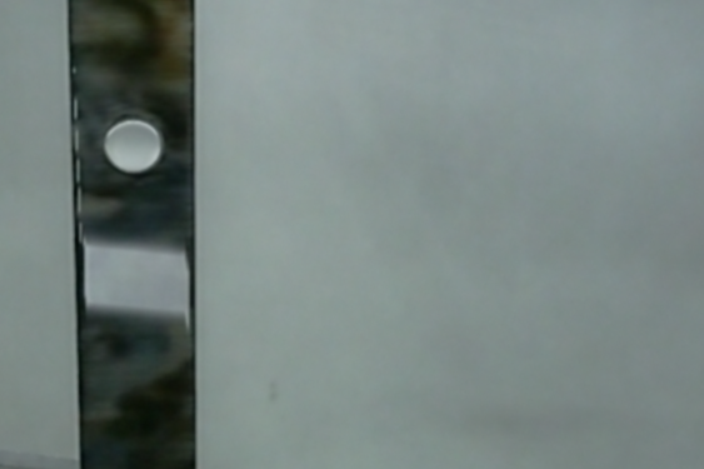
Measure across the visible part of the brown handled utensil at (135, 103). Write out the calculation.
Physical span ≈ 1.2 cm
Edges: (70, 104), (194, 103)
Apparent span = √((194 − 70)² + (104 − 103)²) = 124 px
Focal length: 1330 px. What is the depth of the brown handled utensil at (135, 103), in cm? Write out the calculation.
Depth = focal length × physical span ÷ apparent span = 1330 × 1.2 ÷ 124 = 12.9 cm
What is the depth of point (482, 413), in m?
0.239
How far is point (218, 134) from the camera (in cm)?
21.8
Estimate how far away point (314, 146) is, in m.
0.219
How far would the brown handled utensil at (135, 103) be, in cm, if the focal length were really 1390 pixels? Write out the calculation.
Depth = focal length × physical span ÷ apparent span = 1390 × 1.2 ÷ 124 = 13.5 cm
